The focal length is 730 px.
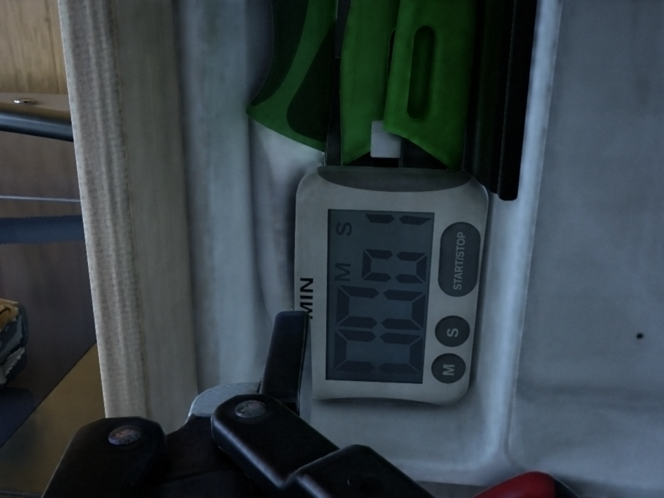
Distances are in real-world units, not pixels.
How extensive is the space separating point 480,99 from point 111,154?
112 millimetres

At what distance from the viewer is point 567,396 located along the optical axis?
0.862ft

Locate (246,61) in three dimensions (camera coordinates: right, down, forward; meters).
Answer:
(-0.027, -0.060, 0.231)

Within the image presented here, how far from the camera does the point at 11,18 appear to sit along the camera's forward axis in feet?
3.30

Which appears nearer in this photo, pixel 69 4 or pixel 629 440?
pixel 69 4

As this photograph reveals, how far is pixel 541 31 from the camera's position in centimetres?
18.6

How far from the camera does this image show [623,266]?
0.24 m

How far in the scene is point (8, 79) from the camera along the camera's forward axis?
103.6 cm

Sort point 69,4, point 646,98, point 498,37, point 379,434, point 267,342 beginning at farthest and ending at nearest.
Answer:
point 267,342 → point 379,434 → point 646,98 → point 498,37 → point 69,4

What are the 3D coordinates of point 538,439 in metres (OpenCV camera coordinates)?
(0.069, 0.064, 0.245)

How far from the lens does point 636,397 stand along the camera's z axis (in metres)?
0.26

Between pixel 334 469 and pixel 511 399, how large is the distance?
0.14 meters

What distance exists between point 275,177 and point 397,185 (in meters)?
0.04

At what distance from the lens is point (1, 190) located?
1.839 ft

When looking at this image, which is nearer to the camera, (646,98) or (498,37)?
(498,37)

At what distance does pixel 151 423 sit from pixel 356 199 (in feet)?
0.43

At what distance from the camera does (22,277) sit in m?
0.41

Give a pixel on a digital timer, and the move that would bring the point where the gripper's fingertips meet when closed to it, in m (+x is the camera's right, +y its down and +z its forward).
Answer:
[423,261], offset (-0.005, -0.015, 0.067)

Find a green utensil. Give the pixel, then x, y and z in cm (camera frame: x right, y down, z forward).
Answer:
(412, 103), at (2.5, -4.5, 22.6)
